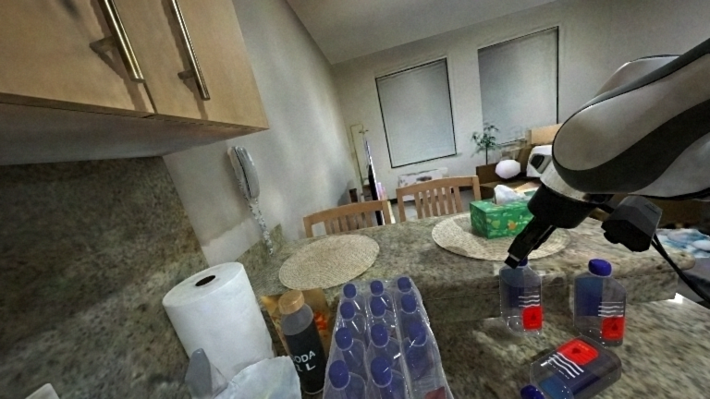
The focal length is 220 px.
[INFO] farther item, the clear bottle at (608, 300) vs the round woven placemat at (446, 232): round woven placemat
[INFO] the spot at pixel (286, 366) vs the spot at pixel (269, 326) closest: spot at pixel (286, 366)
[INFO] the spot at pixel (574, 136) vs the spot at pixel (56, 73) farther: spot at pixel (574, 136)
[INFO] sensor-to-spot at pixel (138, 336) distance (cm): 44
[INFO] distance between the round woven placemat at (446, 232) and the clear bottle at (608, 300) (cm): 43
